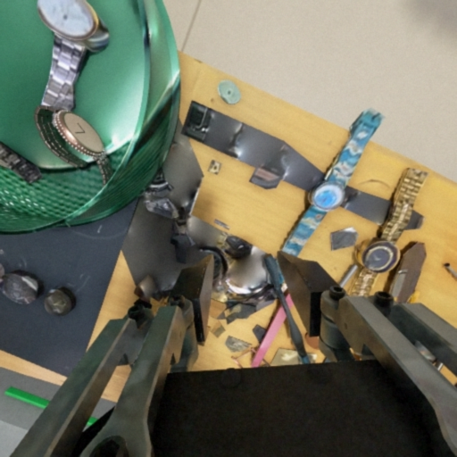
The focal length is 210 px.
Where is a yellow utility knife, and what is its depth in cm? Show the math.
Position in the image: (408, 275)
Endpoints: (396, 269), (420, 275)
Apparent span = √((420 − 396)² + (275 − 269)²) = 25 px
Real span ≈ 2.6 cm
Depth = focal length × real span / apparent span = 210 × 2.6 / 25 = 21.8 cm
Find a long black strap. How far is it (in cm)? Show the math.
Position in the image: (203, 127)
Endpoints: (183, 124), (316, 183)
Apparent span = √((316 − 183)² + (183 − 124)²) = 145 px
Real span ≈ 13.5 cm
Depth = focal length × real span / apparent span = 210 × 13.5 / 145 = 19.6 cm
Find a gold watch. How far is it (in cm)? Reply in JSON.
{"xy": [372, 257], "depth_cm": 20.5}
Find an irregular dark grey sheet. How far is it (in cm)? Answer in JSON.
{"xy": [248, 275], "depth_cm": 22.9}
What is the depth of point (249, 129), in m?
0.19
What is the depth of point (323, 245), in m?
0.22
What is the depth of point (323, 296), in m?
0.07
